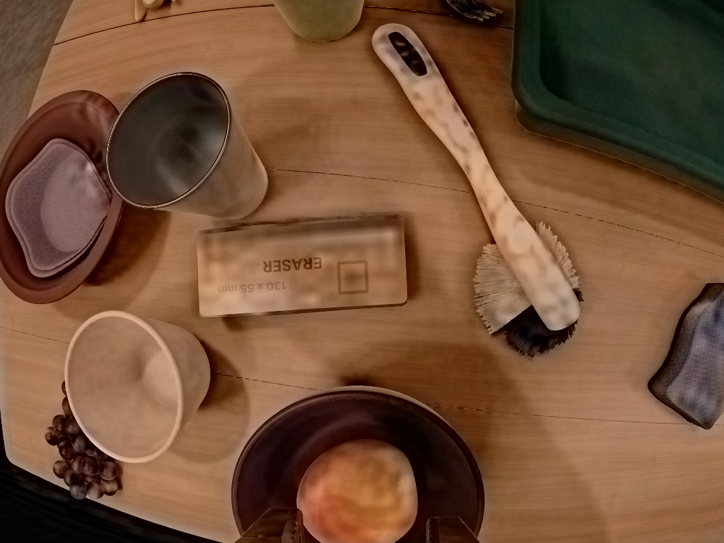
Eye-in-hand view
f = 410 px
Vertical TCP aim correction toward the white cup near (125, 383) (wrist cam): up
the brush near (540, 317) left/right of gripper: right
gripper line-up move for the green tray near (718, 125) (millimeters; positive means right and up): [+316, +283]
fingertip distance (the block eraser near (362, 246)) (millimeters): 159
the metal cup near (182, 161) horizontal side vs hand: left
point (594, 348) side relative to gripper (left/right): right
jaw alignment to point (115, 404) (millimeters; use signs: + is right and up): [-178, +46]
